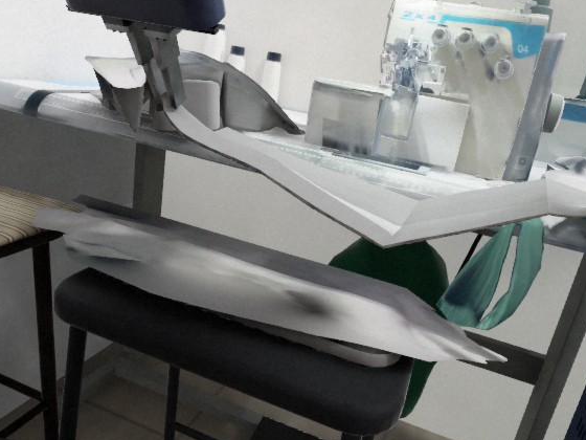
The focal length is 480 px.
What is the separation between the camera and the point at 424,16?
2.277ft

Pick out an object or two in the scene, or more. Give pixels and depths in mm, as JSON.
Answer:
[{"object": "grey fabric strip", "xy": [359, 199], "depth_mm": 534}]

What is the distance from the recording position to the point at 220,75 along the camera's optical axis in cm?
69.3

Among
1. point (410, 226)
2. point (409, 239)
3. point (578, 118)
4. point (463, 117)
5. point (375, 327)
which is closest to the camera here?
point (409, 239)

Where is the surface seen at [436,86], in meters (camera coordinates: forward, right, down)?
(0.685, 0.206, -0.191)

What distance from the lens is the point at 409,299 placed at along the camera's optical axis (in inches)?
23.82

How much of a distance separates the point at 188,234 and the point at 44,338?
0.366 metres

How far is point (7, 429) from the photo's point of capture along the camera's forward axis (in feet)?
2.664

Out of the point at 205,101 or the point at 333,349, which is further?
the point at 205,101

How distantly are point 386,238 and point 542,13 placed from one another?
2.371 ft

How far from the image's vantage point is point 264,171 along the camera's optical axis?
1.509 feet

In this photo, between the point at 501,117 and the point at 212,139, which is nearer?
the point at 212,139

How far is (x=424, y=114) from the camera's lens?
0.685 m

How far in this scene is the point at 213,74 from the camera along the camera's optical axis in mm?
686

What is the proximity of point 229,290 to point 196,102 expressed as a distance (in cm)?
28.4

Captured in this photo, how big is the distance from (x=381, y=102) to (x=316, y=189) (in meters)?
0.259

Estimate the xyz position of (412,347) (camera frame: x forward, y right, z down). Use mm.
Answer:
(495, 124, 132)

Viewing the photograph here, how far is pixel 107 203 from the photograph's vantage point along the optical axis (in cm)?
76.8
